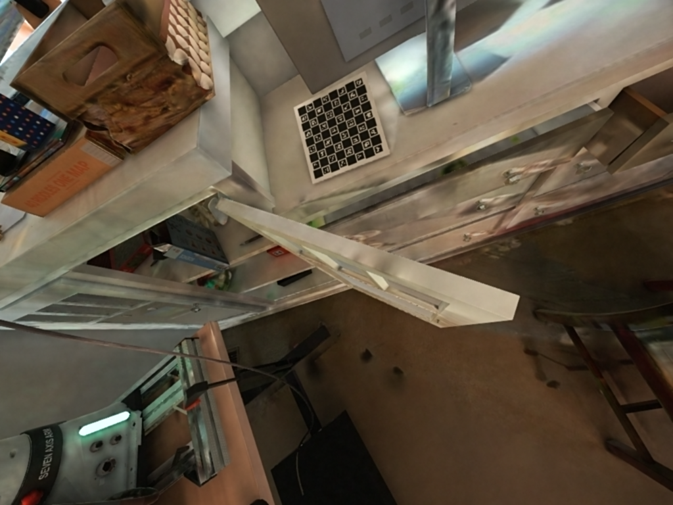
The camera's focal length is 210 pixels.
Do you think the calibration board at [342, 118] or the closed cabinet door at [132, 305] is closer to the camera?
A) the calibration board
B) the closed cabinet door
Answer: A)
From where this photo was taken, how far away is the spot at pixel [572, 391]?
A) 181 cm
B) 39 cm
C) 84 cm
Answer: C)
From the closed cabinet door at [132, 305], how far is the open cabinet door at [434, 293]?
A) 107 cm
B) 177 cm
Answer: A)
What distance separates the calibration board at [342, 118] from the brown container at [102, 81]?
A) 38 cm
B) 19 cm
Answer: A)
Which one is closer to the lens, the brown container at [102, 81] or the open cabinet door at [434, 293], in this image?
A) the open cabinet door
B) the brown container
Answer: A)
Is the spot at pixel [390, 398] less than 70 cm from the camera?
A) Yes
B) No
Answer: B)
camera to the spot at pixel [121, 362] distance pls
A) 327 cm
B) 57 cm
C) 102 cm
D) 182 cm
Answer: C)
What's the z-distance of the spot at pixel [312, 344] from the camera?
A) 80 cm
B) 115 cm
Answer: B)
